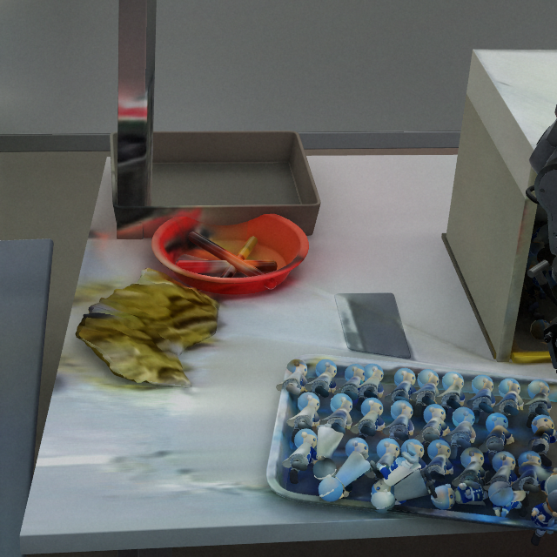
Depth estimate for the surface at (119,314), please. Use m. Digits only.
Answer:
1.62
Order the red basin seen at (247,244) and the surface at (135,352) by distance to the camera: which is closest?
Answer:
surface at (135,352)
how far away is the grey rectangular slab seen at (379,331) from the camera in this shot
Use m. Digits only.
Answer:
1.65
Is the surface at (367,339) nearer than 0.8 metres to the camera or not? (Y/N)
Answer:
N
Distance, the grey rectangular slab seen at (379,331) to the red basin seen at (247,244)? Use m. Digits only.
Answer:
0.23
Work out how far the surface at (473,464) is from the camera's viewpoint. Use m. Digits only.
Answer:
1.39
